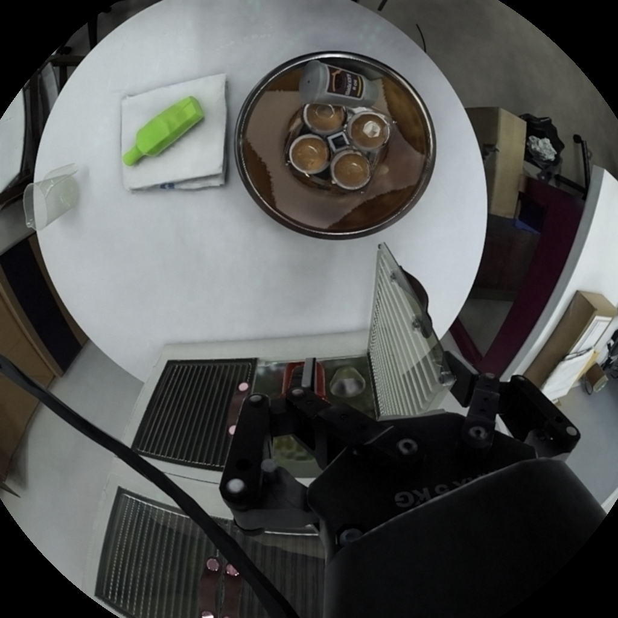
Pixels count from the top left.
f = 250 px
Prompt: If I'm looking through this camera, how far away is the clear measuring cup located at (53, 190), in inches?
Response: 8.0 in

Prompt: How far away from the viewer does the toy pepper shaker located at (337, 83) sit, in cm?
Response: 14.7 cm

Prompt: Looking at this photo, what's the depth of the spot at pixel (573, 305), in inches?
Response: 14.2 in

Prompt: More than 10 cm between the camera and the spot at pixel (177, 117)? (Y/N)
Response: Y

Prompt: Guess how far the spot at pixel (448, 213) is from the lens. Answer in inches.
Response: 11.9 in

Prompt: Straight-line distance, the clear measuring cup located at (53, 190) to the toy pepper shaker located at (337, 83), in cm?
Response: 41.7 cm

